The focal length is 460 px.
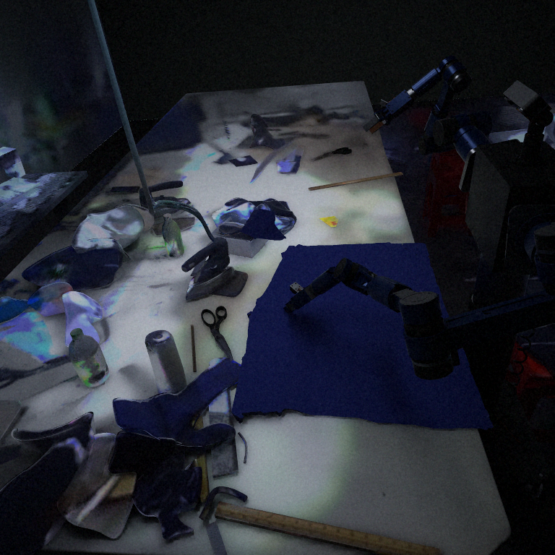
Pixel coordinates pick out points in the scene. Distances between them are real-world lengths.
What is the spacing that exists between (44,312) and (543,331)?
2.00 metres

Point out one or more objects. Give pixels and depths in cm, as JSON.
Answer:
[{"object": "blue fabric strip", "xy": [178, 426], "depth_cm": 114.1}, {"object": "wooden ruler", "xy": [291, 523], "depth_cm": 93.0}, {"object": "black scissors", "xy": [218, 336], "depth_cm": 140.8}]

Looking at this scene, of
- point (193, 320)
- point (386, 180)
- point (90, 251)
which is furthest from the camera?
point (386, 180)

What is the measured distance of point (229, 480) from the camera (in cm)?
103.2

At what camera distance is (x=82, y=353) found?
1234mm

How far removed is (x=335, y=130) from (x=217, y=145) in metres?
0.77

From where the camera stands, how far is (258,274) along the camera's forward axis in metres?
1.70

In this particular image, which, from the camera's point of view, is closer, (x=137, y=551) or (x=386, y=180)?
(x=137, y=551)

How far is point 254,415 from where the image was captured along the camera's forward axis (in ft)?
3.85

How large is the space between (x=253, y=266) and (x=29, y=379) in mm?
821

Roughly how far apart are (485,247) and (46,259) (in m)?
1.54

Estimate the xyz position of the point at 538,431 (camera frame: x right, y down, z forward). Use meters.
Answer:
(1.102, 0.648, 1.946)

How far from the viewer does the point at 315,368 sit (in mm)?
1285

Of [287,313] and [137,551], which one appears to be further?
[287,313]

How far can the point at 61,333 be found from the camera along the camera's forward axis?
151.6cm

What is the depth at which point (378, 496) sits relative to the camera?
0.97m

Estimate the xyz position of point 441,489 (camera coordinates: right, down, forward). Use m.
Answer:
(0.347, 0.447, 0.973)

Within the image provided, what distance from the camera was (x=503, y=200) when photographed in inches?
44.03
